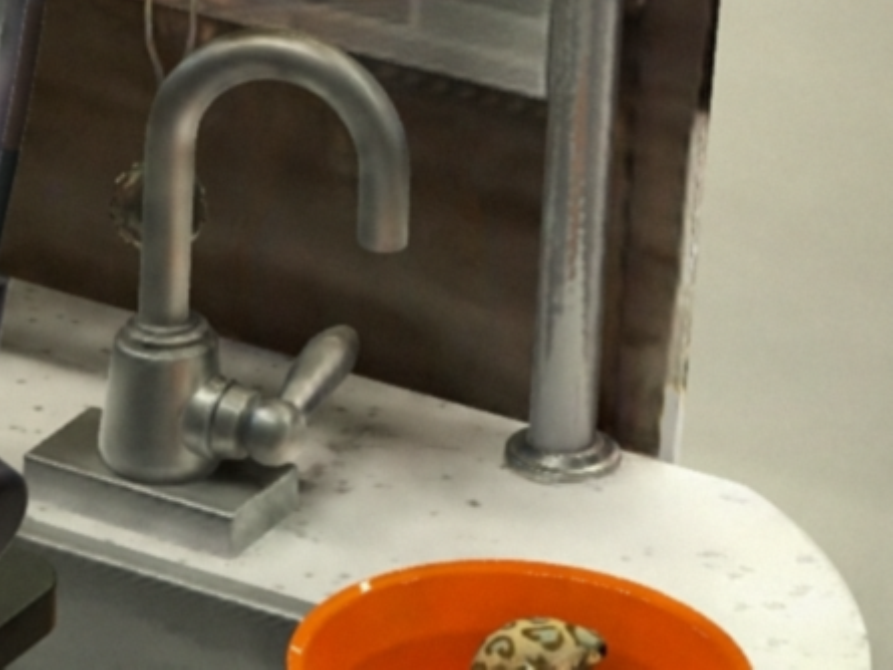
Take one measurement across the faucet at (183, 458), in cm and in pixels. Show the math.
True size ≈ 7.9 cm
Edge pixels: (104, 399), (274, 527)
Size in the image = √((274 - 104)² + (527 - 399)²) = 213 px
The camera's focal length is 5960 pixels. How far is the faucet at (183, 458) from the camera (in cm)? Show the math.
Depth = focal length × true size / size in the image = 5960 × 7.9 / 213 = 221.1 cm
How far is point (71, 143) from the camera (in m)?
2.365
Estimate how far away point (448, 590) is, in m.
2.091
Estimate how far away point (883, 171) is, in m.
3.891
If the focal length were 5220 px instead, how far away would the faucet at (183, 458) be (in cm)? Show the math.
Depth = focal length × true size / size in the image = 5220 × 7.9 / 213 = 193.6 cm
